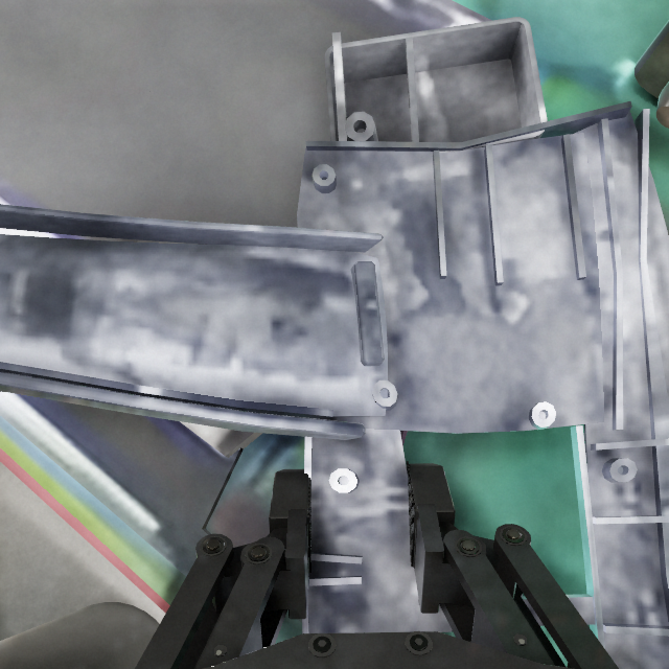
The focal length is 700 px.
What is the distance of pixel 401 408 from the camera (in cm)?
16.9

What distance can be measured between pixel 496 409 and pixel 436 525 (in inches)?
1.39

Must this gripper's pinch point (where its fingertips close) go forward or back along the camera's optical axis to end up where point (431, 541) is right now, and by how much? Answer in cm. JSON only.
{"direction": "back", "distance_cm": 3.0}

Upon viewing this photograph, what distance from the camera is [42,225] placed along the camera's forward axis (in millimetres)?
162

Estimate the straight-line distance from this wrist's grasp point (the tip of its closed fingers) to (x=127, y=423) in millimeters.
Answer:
76

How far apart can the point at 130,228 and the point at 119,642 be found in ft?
1.522

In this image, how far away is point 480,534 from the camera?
204 mm

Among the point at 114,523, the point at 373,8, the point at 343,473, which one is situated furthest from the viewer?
the point at 373,8

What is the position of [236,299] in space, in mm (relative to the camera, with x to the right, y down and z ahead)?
(-24, -8, 167)

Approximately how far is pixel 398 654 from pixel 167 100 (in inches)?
7.15

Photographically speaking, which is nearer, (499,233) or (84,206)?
(499,233)

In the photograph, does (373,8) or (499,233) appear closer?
(499,233)

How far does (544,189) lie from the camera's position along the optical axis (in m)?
0.178

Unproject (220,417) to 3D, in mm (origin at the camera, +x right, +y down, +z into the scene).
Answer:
(-25, 18, 149)

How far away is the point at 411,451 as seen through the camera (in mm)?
210

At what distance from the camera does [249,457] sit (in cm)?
21.0

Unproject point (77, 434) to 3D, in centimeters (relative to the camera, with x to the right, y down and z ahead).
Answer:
(-7.6, 3.0, 20.6)

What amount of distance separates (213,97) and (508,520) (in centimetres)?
16.1

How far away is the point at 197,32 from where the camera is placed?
9.15 inches

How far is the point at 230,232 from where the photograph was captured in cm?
16.5

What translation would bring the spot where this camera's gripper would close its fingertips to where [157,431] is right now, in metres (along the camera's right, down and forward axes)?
(-0.058, -0.009, 0.032)

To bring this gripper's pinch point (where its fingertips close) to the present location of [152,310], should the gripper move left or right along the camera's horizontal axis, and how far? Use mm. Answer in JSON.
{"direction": "left", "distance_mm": 49}

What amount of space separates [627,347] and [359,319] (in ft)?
0.218

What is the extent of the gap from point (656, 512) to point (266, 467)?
0.107m

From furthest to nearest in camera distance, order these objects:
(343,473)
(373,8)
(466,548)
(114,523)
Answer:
1. (373,8)
2. (114,523)
3. (343,473)
4. (466,548)

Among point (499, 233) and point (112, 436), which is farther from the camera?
point (112, 436)

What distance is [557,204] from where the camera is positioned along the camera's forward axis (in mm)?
177
